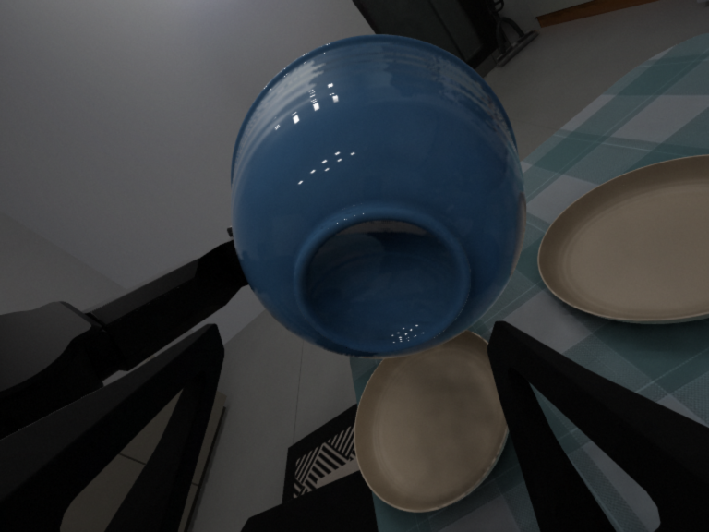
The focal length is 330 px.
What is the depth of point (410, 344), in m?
0.141
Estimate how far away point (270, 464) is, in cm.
125.5
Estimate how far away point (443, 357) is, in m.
0.415
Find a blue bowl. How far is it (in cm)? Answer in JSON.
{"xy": [417, 138], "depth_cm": 11.1}
